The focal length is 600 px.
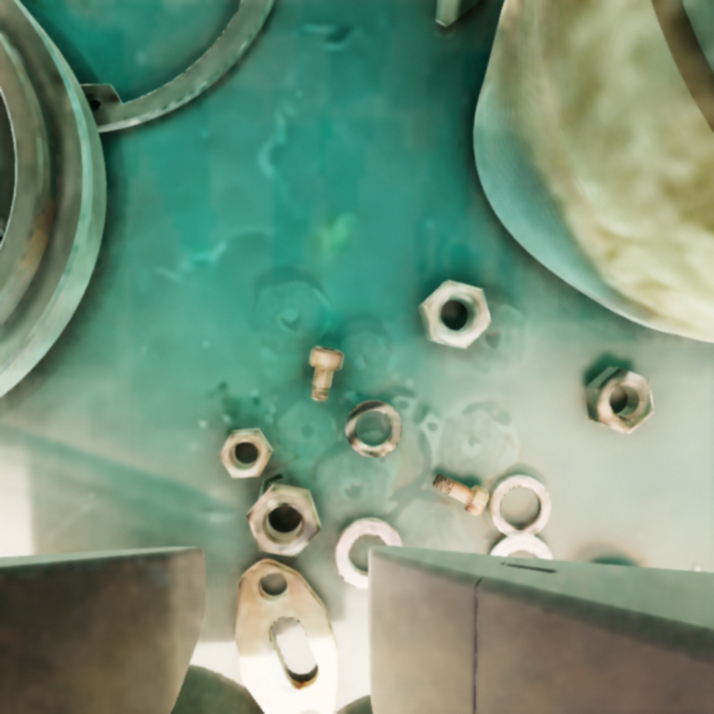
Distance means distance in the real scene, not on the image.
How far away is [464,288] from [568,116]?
4.6 cm

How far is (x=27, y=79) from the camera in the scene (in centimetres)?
9.5

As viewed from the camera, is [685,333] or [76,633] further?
[685,333]

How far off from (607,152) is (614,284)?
0.100ft

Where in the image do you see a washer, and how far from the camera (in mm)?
[360, 575], 119 mm

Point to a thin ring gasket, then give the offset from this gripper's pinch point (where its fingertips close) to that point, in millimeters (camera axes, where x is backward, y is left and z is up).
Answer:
(254,17), offset (-33, 10, 96)

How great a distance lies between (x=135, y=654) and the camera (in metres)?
0.060

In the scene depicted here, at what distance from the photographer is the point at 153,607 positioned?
0.210ft

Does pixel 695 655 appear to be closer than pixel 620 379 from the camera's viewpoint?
Yes

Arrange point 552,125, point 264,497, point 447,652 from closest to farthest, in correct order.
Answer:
point 447,652 < point 552,125 < point 264,497

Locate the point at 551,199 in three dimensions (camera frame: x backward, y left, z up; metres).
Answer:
(-0.093, -0.030, 0.024)

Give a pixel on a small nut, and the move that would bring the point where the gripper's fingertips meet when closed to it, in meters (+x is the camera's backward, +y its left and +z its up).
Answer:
(265, 454), offset (-0.031, 0.008, 0.012)

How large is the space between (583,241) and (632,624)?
8.2 cm

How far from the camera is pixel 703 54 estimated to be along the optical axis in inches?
2.11

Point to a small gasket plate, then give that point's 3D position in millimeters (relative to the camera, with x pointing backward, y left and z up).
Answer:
[284,694], at (-117, 14, -66)

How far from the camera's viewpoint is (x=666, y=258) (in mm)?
73

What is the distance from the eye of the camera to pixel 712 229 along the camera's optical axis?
63 millimetres

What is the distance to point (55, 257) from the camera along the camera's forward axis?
0.099 meters

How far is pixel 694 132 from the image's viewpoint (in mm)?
56

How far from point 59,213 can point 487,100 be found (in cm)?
7.5

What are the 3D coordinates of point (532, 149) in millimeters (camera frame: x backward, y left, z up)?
(-91, -27, 31)

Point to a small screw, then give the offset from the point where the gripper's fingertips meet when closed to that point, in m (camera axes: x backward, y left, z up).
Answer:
[321,388], offset (-0.032, -0.003, 0.024)
